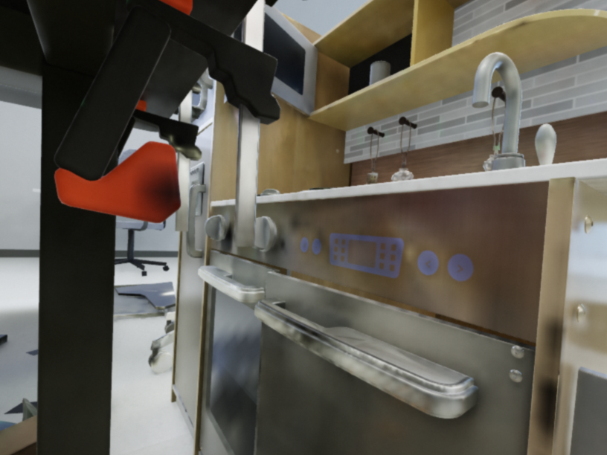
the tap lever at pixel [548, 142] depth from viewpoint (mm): 332
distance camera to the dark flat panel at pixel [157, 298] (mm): 1905
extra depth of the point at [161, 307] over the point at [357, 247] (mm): 1438
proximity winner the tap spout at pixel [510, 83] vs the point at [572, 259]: point at [572, 259]
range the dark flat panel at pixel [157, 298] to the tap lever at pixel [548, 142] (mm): 2032
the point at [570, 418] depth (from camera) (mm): 153
